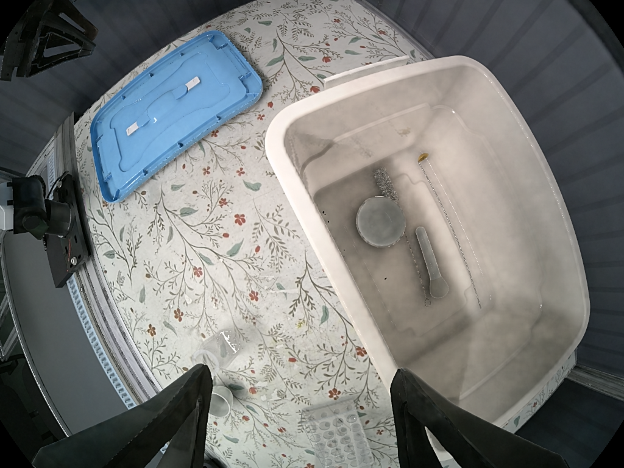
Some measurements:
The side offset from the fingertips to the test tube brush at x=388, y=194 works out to 11.2 centimeters right.
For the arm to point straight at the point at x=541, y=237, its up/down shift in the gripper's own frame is 2.0 centimeters up.
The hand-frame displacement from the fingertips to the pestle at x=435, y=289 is 16.8 centimeters right, 7.8 centimeters down and 18.3 centimeters forward.
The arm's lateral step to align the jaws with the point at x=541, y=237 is 25.4 centimeters right.
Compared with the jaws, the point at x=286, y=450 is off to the left.
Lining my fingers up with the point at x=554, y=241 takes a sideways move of 25.7 centimeters right.
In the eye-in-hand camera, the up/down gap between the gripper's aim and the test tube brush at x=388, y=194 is 3.0 centimeters up.
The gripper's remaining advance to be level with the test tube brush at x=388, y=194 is 25.4 centimeters.
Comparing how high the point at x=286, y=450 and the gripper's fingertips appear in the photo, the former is lower.
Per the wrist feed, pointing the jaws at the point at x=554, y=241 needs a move up.
